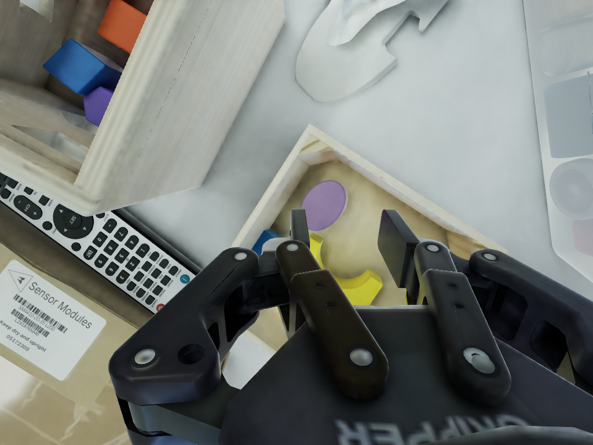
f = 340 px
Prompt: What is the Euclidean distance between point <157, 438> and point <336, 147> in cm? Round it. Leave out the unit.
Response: 16

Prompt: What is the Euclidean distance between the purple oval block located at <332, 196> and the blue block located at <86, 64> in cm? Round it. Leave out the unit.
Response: 17

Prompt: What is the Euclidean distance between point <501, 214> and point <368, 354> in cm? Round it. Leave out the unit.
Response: 25

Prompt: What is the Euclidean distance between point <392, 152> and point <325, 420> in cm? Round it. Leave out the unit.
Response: 22

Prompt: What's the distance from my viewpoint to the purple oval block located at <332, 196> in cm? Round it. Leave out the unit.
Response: 20

